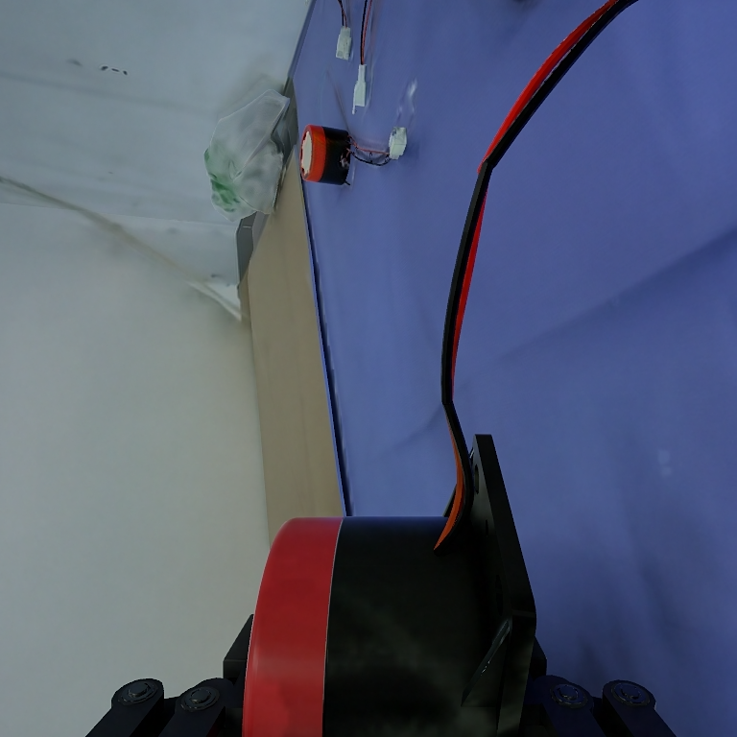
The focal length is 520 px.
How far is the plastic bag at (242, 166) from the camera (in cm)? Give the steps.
Physical size: about 16.6 cm
Endpoints: (237, 220), (248, 103)
Apparent size = sqrt((248 - 237)^2 + (220 - 103)^2) = 118 px
Distance = focal length * physical size / apparent size = 520 * 16.6 / 118 = 73.2 cm
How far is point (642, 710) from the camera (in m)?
0.078
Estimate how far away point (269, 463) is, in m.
0.904
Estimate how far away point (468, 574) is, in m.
0.088
